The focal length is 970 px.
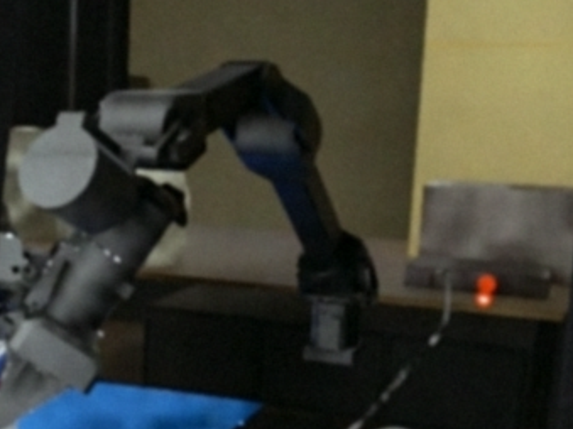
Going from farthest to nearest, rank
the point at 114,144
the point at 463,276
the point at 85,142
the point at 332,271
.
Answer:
the point at 463,276
the point at 332,271
the point at 114,144
the point at 85,142

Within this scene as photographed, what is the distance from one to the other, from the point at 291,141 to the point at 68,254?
31.3 cm

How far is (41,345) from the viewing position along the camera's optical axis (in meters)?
0.595

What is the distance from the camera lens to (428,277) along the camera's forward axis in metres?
1.624

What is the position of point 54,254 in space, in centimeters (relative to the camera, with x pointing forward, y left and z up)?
(66.6, 16.1, -2.7)

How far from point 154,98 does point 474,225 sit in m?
1.156

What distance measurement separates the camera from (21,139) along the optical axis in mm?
1950

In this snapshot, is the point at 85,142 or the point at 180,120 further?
the point at 180,120

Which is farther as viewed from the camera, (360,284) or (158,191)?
(360,284)

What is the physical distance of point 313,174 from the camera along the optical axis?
1.008 m

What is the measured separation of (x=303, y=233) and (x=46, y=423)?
0.366m

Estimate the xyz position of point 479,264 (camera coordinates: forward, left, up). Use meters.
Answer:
(1.683, -0.323, -0.086)

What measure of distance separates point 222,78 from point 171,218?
16.7 centimetres

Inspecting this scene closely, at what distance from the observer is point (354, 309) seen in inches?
45.98

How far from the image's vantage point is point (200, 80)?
0.809 meters

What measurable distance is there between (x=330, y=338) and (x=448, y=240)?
67.6 cm

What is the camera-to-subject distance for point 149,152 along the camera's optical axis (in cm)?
65.6

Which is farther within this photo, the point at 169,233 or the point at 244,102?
the point at 169,233

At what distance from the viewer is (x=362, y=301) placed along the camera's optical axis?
1.151 m

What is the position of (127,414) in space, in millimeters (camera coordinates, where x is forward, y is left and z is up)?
(894, 149, -188)

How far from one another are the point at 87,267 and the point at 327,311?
21.05 inches

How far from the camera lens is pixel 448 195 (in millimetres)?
1776

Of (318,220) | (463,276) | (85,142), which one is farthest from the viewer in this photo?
(463,276)
